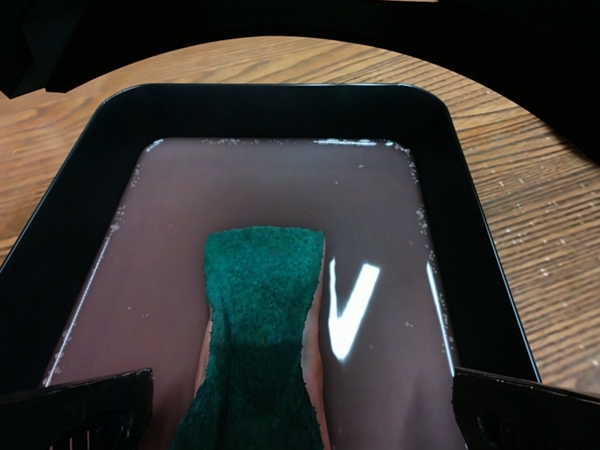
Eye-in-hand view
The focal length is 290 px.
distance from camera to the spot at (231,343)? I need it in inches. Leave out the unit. 4.2
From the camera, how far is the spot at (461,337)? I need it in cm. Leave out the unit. 11.8
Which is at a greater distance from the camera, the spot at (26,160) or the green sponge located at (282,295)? spot at (26,160)
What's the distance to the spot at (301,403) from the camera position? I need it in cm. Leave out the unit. 9.8
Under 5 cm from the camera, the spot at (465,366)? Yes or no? no
